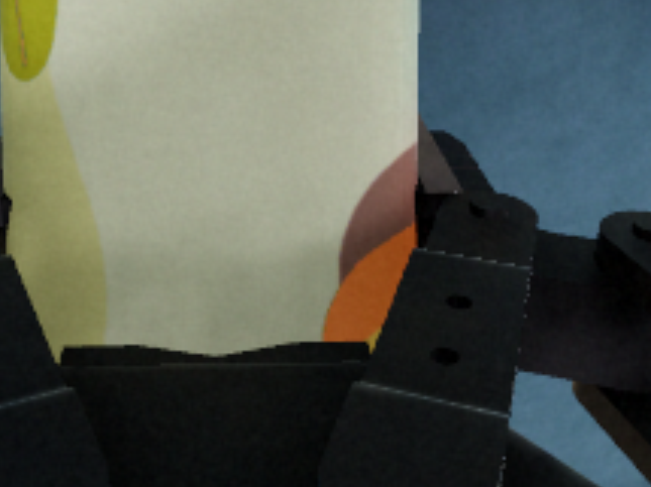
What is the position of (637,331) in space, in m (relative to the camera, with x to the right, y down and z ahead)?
(0.037, 0.010, 0.114)

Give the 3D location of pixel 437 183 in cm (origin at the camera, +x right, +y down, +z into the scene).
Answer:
(1.5, -0.9, 12.6)

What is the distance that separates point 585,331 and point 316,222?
1.38 inches

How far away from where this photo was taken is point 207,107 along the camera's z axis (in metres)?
0.112

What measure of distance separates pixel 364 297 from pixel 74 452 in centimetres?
5.9

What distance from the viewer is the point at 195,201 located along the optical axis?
0.114 metres

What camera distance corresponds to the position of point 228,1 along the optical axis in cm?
11.0

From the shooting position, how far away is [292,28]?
11.1 centimetres

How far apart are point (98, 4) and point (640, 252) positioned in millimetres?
71

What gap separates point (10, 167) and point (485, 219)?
0.202 ft

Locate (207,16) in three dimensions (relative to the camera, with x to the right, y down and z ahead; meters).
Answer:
(-0.015, -0.028, 0.110)

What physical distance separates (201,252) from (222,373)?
31 mm

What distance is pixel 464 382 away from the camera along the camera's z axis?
7.9 centimetres

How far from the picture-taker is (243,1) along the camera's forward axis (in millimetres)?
110

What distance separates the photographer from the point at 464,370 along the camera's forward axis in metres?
0.080

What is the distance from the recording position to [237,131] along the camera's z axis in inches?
4.46

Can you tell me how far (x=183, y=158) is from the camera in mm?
113
